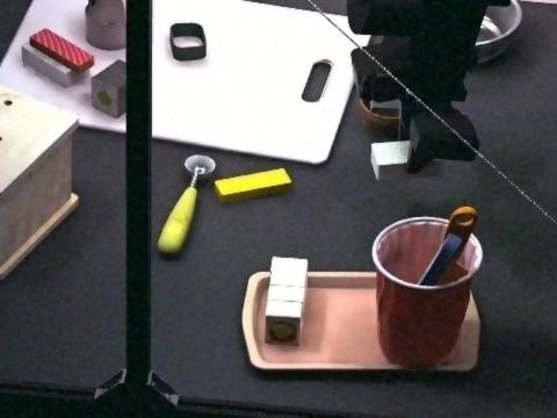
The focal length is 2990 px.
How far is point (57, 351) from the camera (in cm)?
284.3
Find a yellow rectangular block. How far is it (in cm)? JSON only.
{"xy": [245, 184], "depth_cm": 304.4}
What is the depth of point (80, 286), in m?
2.920
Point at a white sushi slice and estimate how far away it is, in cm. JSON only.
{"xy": [275, 294], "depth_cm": 286.0}
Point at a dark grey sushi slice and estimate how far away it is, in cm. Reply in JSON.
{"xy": [107, 86], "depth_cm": 310.8}
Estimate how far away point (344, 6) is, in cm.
332.2
